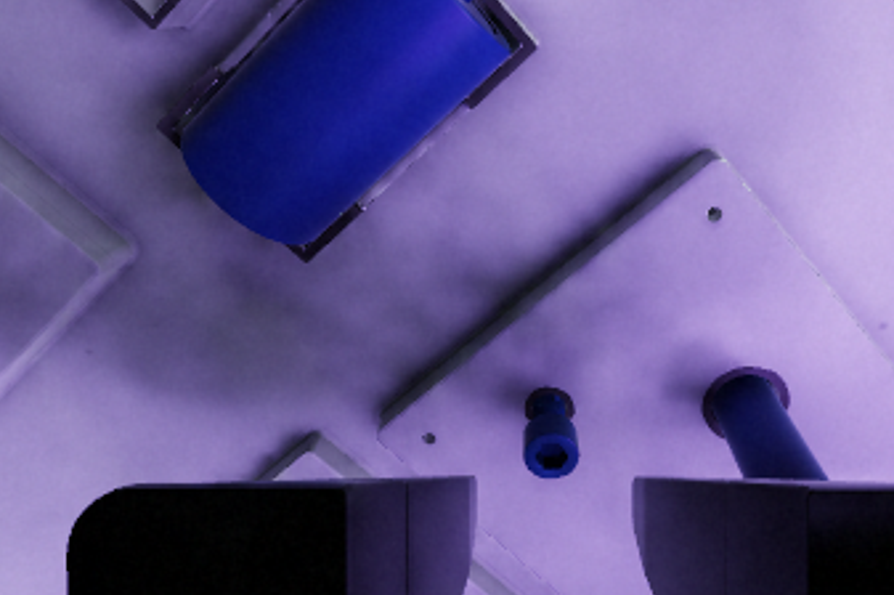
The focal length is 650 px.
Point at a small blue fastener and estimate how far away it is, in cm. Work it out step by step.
Location: (550, 442)
Endpoints: (551, 393), (551, 478)
Apparent span = 478 − 393 = 85 px
True span ≈ 2.0 cm
Depth = focal length × true span ÷ apparent span = 650 × 2.0 ÷ 85 = 15.3 cm
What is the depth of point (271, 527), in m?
0.067
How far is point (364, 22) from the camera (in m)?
0.108
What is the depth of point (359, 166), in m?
0.121
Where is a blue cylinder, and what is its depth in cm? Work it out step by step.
Location: (754, 452)
Endpoints: (735, 457), (792, 421)
Apparent span = √((792 − 735)² + (457 − 421)²) = 67 px
True span ≈ 1.5 cm
Depth = focal length × true span ÷ apparent span = 650 × 1.5 ÷ 67 = 14.6 cm
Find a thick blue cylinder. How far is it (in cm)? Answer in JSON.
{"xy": [327, 81], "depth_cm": 11.1}
